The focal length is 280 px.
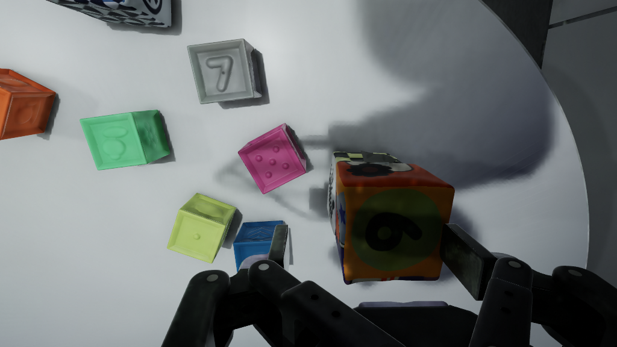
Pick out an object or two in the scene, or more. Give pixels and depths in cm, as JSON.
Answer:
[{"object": "orange purple patterned cube", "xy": [373, 217], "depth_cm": 19.8}, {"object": "grey cube", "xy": [231, 77], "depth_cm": 27.2}, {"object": "yellow green cube", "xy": [203, 241], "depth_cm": 31.9}, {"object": "pink cube", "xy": [270, 170], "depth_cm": 29.8}]

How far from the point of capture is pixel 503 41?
31.0cm

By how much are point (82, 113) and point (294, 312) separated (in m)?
0.374

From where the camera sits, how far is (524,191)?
360mm

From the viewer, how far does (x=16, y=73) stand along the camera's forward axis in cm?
31.2

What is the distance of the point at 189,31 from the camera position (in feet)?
0.999

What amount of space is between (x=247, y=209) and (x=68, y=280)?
0.910 feet

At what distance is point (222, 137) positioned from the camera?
1.106 ft

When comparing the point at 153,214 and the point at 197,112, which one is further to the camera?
the point at 153,214

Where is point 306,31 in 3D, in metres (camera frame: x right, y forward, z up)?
(-0.002, 0.306, 0.155)

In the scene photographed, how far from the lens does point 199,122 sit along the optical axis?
0.332m

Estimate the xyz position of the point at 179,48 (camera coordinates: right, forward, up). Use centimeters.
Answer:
(-14.3, 30.9, 13.9)

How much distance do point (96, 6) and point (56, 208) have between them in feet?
0.872

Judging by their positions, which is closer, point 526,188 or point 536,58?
point 526,188

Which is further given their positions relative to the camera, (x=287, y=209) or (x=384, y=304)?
(x=287, y=209)

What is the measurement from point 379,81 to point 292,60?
0.102 m

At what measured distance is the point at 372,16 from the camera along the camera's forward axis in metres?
0.302

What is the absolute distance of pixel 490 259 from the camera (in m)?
0.119
